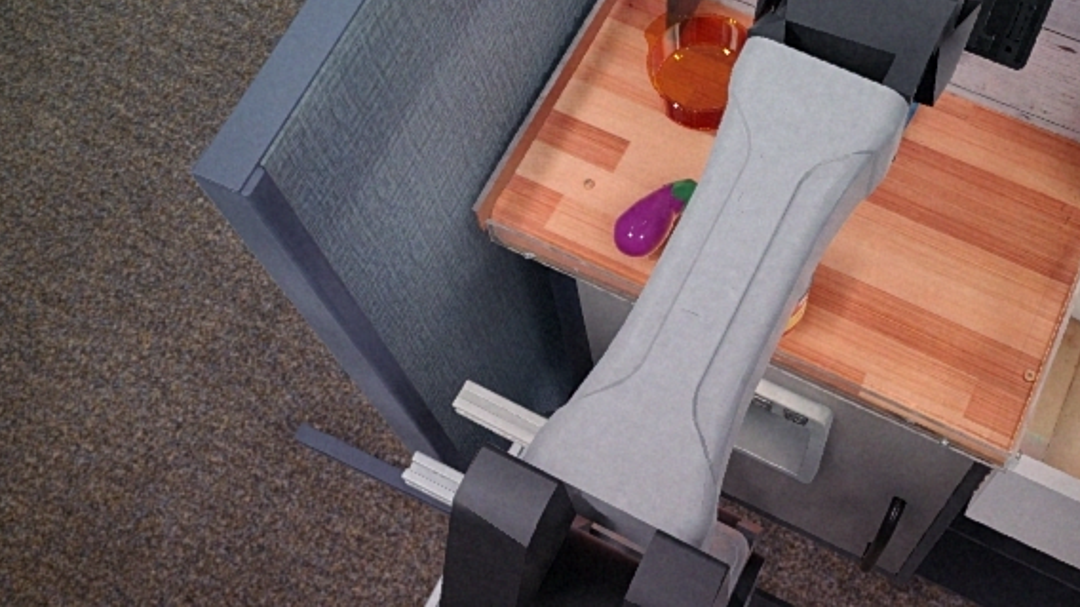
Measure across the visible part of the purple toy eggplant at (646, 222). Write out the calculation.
Physical size ≈ 7.4 cm
Endpoints: (619, 251), (690, 179)
Size in pixels = √((690 - 619)² + (251 - 179)²) = 101 px
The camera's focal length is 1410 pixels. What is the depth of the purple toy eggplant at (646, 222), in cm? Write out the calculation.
Depth = focal length × physical size / size in pixels = 1410 × 7.4 / 101 = 103.3 cm
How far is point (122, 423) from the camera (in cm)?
149.9
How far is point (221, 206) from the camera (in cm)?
79.4
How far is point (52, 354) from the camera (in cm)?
153.7
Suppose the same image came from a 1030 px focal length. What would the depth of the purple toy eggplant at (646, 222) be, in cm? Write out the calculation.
Depth = focal length × physical size / size in pixels = 1030 × 7.4 / 101 = 75.5 cm
